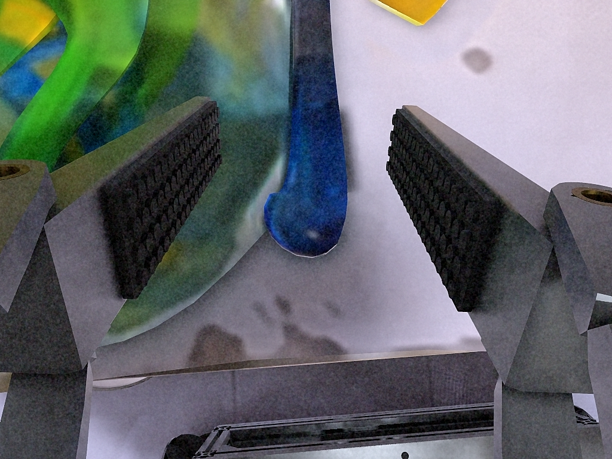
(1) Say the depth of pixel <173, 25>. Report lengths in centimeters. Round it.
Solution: 20 cm
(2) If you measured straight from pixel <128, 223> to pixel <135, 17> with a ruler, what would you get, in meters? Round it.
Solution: 0.16 m
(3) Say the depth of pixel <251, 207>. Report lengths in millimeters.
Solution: 183 mm
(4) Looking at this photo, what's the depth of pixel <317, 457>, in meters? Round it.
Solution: 0.53 m
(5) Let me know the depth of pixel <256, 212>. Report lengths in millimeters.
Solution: 182 mm
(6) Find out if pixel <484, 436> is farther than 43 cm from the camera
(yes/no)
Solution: Yes
